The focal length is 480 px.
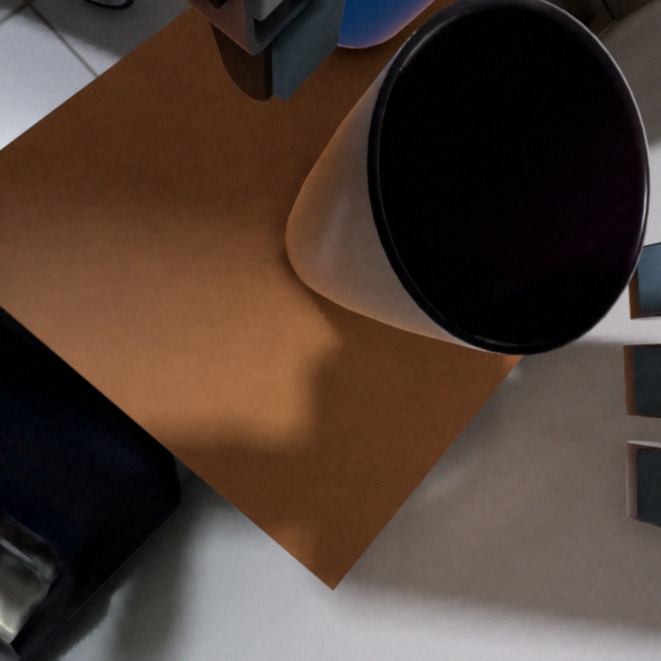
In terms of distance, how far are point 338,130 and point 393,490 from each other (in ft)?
0.631

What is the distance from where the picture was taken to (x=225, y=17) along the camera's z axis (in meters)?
0.087

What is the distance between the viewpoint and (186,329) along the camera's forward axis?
0.722 ft

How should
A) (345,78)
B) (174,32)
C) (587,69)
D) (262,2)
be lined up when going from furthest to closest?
1. (345,78)
2. (174,32)
3. (587,69)
4. (262,2)

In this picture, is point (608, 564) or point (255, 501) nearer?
point (608, 564)

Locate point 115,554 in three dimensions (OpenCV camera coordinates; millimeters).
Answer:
(-164, 171, 368)

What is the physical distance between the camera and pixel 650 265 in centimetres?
15.8

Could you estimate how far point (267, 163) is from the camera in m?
0.230

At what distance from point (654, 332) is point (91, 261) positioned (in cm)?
27.9

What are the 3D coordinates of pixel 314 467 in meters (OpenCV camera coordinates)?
(-0.008, 0.070, 0.246)

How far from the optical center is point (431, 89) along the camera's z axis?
0.160 metres

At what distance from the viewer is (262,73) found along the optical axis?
0.106 meters

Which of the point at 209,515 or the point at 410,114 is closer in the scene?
the point at 410,114

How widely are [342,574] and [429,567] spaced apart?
4.9cm

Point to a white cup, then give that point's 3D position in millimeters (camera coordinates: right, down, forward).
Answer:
(504, 106), at (58, -75, 161)

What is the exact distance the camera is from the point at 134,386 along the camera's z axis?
21.3cm

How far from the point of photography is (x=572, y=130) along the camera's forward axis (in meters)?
0.152

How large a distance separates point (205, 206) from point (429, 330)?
0.136 m
